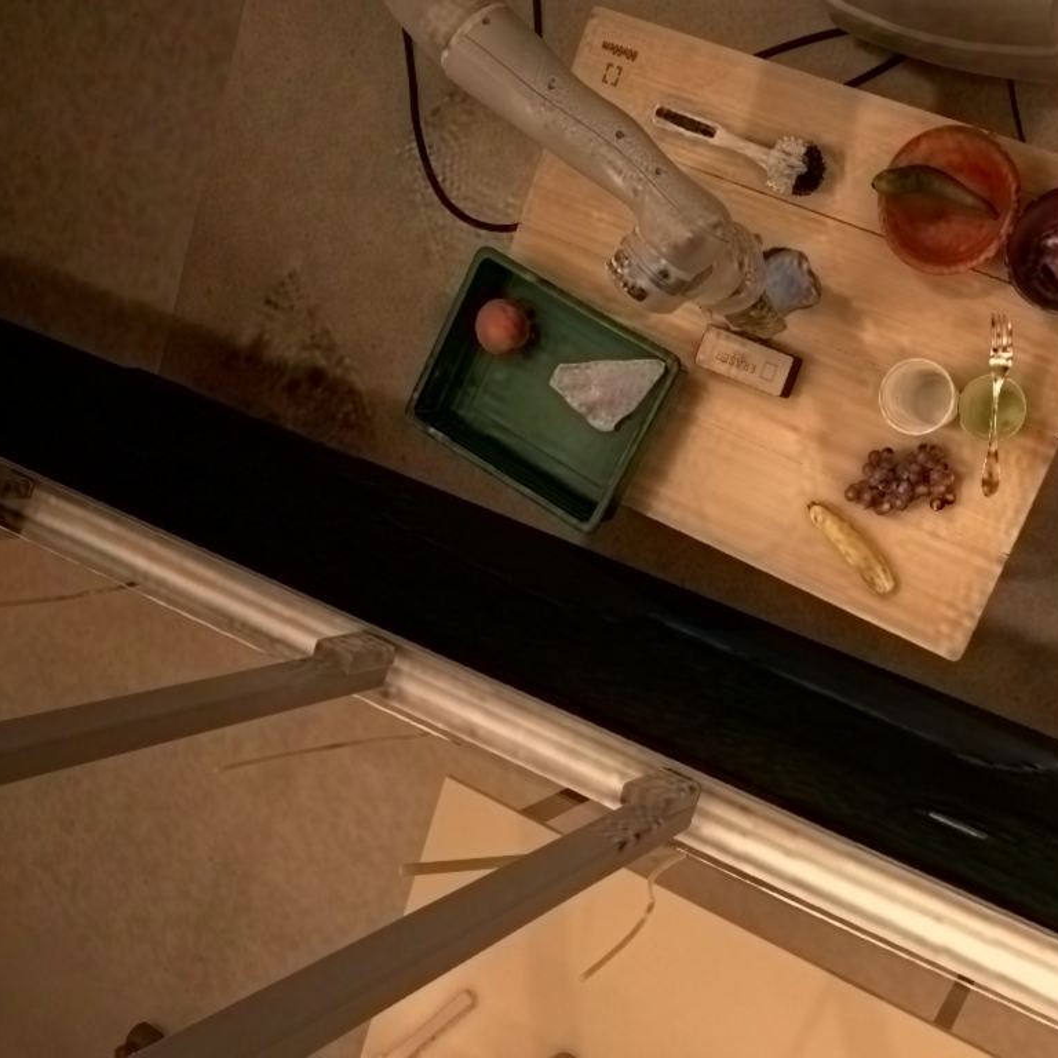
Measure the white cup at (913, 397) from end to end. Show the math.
Real size ≈ 8.7 cm
Edges: (883, 415), (950, 377)
Apparent size = √((950 - 883)² + (415 - 377)²) = 77 px
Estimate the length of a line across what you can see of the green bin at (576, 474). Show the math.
Real size ≈ 33.2 cm
Edges: (438, 333), (645, 453)
Apparent size = √((645 - 438)² + (453 - 333)²) = 239 px
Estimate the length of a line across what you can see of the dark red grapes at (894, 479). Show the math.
Real size ≈ 12.5 cm
Edges: (851, 484), (953, 474)
Apparent size = √((953 - 851)² + (484 - 474)²) = 102 px
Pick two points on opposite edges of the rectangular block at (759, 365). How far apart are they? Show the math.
Real size ≈ 13.2 cm
Edges: (700, 342), (796, 379)
Apparent size = √((796 - 700)² + (379 - 342)²) = 103 px
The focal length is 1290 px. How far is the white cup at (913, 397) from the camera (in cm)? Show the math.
Distance = focal length · real size / apparent size = 1290 · 8.7 / 77 = 145.8 cm
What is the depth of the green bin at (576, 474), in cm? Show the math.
Distance = focal length · real size / apparent size = 1290 · 33.2 / 239 = 179.2 cm
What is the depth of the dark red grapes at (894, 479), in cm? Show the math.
Distance = focal length · real size / apparent size = 1290 · 12.5 / 102 = 158.1 cm
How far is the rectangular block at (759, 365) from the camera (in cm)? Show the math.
Distance = focal length · real size / apparent size = 1290 · 13.2 / 103 = 165.3 cm
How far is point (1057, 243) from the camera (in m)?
1.497
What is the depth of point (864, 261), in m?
1.592
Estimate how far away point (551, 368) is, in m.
1.758
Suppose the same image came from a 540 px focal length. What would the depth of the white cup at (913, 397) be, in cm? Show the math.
Distance = focal length · real size / apparent size = 540 · 8.7 / 77 = 61.0 cm
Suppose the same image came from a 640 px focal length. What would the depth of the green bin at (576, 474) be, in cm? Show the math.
Distance = focal length · real size / apparent size = 640 · 33.2 / 239 = 88.9 cm
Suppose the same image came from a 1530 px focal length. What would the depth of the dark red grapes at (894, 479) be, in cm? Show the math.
Distance = focal length · real size / apparent size = 1530 · 12.5 / 102 = 187.5 cm
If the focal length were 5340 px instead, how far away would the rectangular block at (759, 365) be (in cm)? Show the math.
Distance = focal length · real size / apparent size = 5340 · 13.2 / 103 = 684.3 cm
